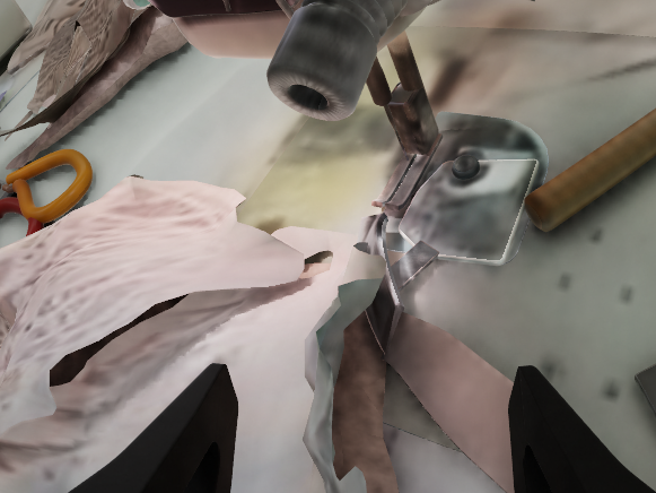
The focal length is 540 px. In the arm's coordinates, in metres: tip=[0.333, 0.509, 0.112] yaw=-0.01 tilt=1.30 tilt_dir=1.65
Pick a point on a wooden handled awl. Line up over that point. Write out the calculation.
Wooden handled awl: at (654, 126)
Going straight down, the gripper lands at: (429, 447)
Offset right in the image ≈ 0.083 m
Offset up in the image ≈ 0.084 m
Image right, in the arm's axes = (cos(yaw), sin(yaw)) = (cos(-0.01), sin(-0.01)) = (1.000, -0.010)
Image up, in the arm's axes = (-sin(yaw), cos(yaw)) = (0.010, 1.000)
Move = offset right × image right + offset up × image up = 0.083 × (1.000, -0.010) + 0.084 × (0.010, 1.000) = (0.084, 0.083) m
Target = tip + move = (0.333, 0.509) + (0.084, 0.083) = (0.417, 0.592) m
Length of the move = √(0.084² + 0.083²) = 0.118 m
Already lined up (within 0.02 m)? 0.118 ≥ 0.02, so no
